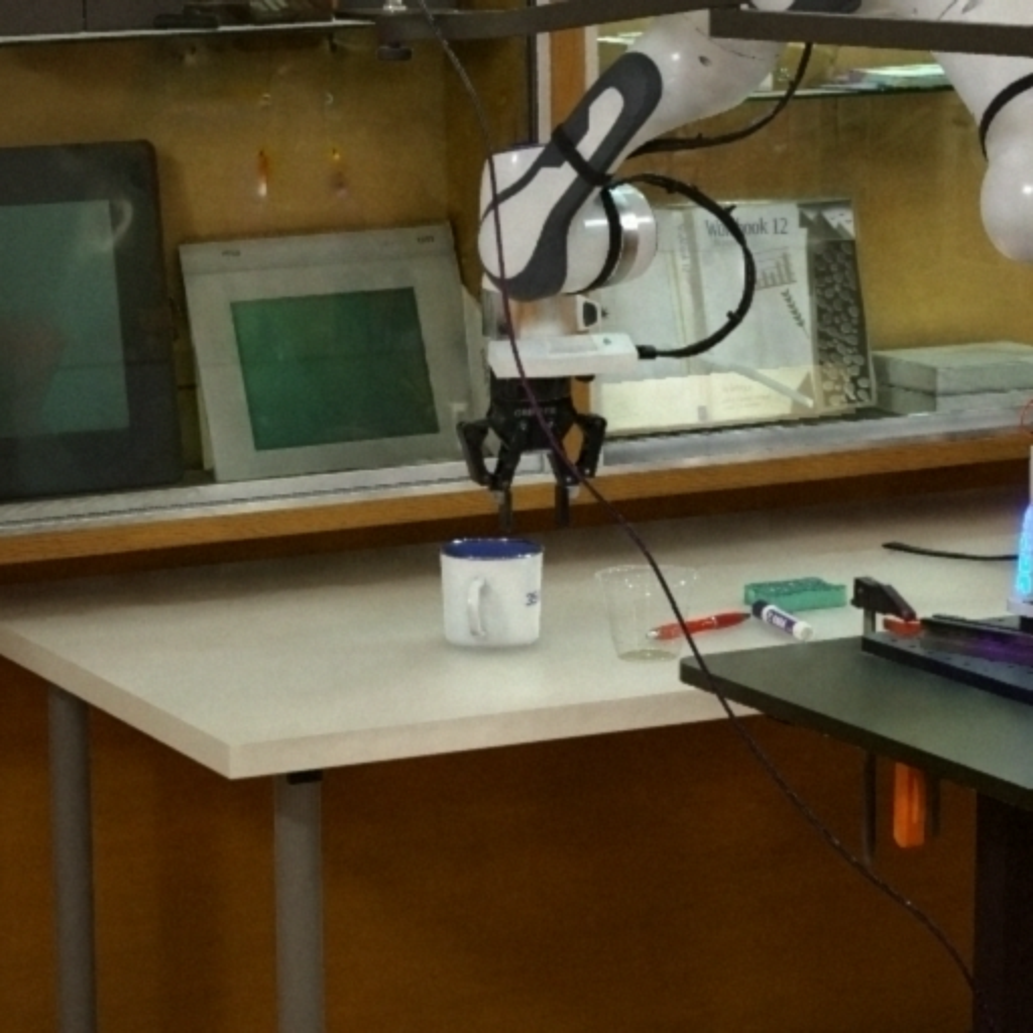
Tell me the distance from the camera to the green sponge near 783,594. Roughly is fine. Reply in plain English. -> The distance from the camera to the green sponge near 783,594 is 13 feet.
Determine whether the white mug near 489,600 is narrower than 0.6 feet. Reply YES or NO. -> YES.
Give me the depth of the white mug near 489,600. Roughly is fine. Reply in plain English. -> From where the picture was taken, the white mug near 489,600 is about 13 feet away.
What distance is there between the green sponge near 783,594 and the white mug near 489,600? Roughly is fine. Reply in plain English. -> The distance of the green sponge near 783,594 from the white mug near 489,600 is about 1 foot.
